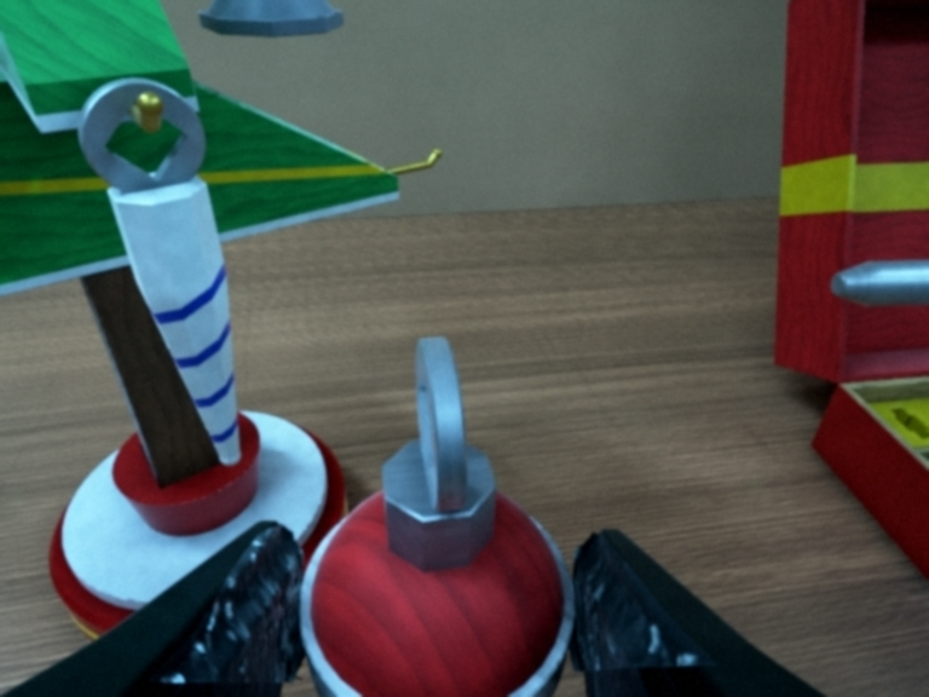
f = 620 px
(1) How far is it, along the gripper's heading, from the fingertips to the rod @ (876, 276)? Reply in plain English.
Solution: 30 mm along the approach axis.
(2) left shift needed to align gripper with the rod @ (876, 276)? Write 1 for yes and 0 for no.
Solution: 0
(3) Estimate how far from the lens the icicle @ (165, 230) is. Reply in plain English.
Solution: Looks like 106 mm.
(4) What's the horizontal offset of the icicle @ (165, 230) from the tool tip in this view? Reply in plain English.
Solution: Best guess: 47 mm to the left.
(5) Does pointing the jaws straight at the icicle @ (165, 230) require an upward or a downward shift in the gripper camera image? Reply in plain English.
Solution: The answer is up.
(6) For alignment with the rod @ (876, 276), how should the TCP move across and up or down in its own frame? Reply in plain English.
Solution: You'd move 75 mm to the right and 35 mm up.
